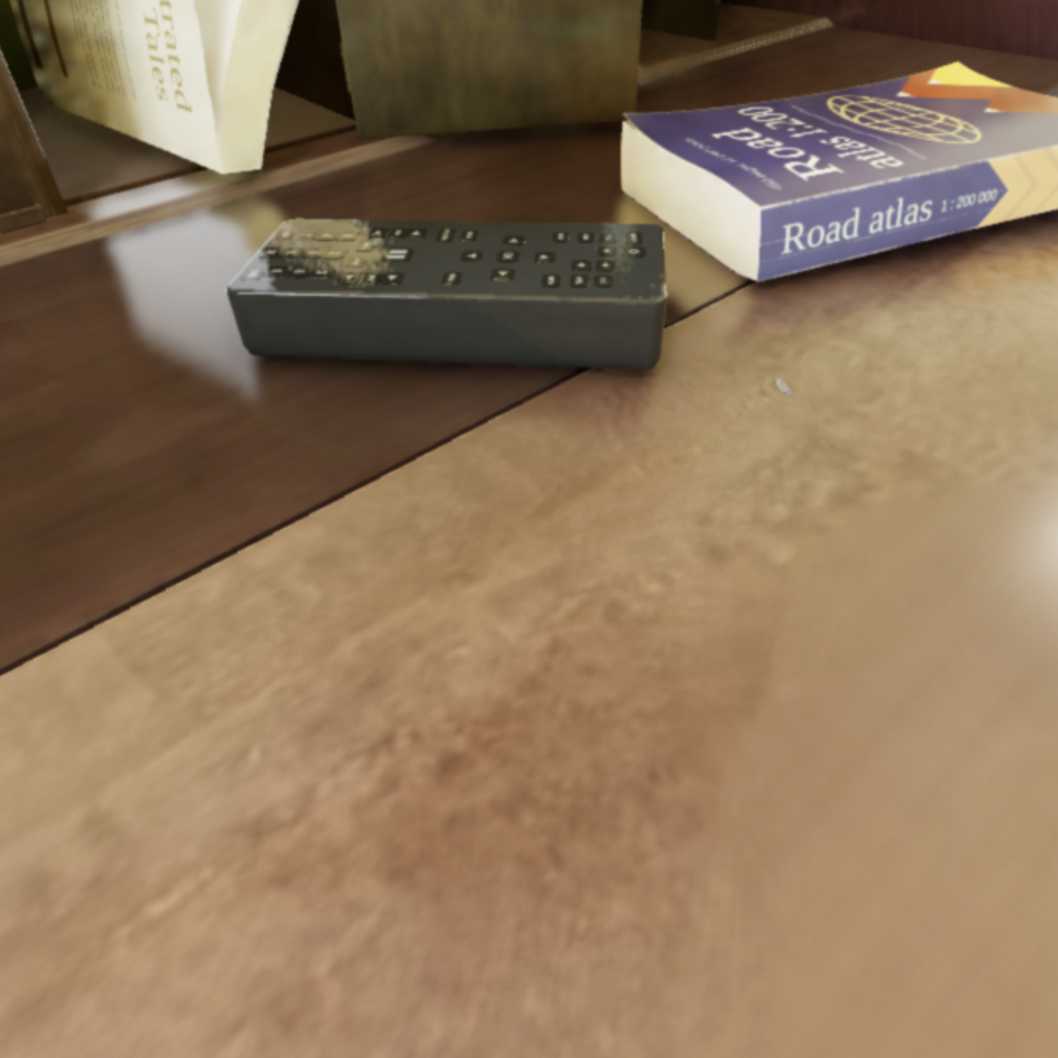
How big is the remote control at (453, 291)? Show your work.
True size ≈ 13.5 cm
Endpoints: (227, 286), (665, 297)
Size in pixels = √((665 − 227)² + (297 − 286)²) = 438 px
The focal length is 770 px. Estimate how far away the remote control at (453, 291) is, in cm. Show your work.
Distance = focal length × true size ÷ size in pixels = 770 × 13.5 ÷ 438 = 23.7 cm
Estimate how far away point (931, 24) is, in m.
0.55
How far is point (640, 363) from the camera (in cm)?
23.8
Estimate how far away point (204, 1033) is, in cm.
12.4
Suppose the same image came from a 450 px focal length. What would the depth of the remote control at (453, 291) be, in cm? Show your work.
Distance = focal length × true size ÷ size in pixels = 450 × 13.5 ÷ 438 = 13.9 cm
